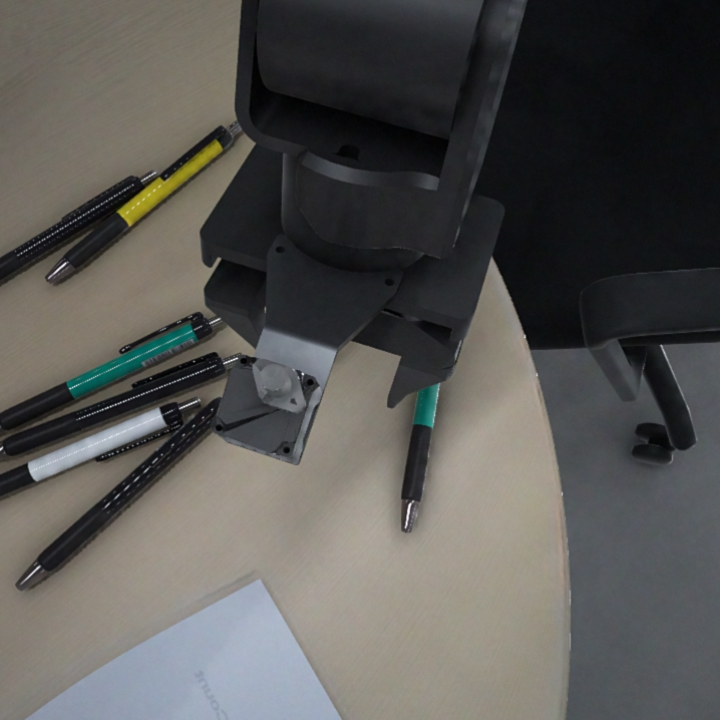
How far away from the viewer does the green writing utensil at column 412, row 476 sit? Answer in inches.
15.5 inches
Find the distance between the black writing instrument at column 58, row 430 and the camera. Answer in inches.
15.8 inches
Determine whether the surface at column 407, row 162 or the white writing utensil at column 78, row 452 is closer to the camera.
The surface at column 407, row 162
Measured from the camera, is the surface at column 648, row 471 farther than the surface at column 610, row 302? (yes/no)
Yes
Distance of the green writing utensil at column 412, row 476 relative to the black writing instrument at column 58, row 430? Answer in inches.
7.1 inches
